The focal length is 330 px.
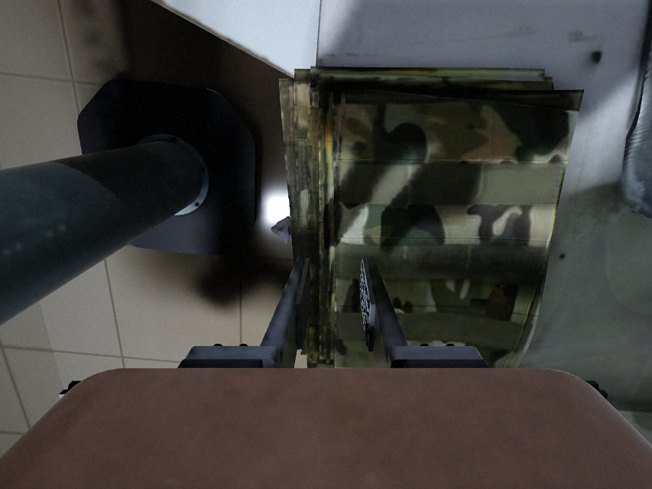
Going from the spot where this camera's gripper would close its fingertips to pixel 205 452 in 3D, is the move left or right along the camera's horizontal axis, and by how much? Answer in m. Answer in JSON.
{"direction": "left", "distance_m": 0.029}

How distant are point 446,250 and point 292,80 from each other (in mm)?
137

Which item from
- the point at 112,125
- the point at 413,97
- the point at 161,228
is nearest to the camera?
the point at 413,97

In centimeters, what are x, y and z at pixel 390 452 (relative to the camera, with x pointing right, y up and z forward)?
(1.2, -3.9, 6.2)

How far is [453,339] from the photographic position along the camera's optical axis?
0.765ft

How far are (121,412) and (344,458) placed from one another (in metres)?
0.05

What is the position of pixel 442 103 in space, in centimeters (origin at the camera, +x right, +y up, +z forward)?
(6.3, 7.5, 17.5)

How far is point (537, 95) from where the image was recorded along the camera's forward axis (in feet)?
0.56

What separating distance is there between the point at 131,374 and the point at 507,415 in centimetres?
8.8

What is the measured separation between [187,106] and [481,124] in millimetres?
821

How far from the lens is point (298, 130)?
0.19 m

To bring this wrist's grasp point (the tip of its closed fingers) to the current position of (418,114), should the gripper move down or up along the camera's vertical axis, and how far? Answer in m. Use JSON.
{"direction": "up", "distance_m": 0.088}

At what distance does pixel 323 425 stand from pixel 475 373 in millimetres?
40

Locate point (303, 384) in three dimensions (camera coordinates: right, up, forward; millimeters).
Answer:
(-5, -33, 79)

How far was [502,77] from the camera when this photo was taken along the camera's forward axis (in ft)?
0.59

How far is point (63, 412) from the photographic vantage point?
74 millimetres

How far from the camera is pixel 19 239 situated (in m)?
0.39

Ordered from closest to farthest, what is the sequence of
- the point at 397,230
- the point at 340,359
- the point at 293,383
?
the point at 293,383 → the point at 397,230 → the point at 340,359

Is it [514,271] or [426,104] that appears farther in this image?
[514,271]

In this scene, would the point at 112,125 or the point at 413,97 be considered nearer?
the point at 413,97

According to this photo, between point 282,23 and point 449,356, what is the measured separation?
41.7cm

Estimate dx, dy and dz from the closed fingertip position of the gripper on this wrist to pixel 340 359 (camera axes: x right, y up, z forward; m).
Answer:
(0.006, -0.067, 0.060)

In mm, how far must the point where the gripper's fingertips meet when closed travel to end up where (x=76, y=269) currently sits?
469

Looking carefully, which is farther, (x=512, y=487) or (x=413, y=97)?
(x=413, y=97)

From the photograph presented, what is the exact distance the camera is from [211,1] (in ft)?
1.25

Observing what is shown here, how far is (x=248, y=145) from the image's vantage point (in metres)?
0.85

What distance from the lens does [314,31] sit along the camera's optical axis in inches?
15.17
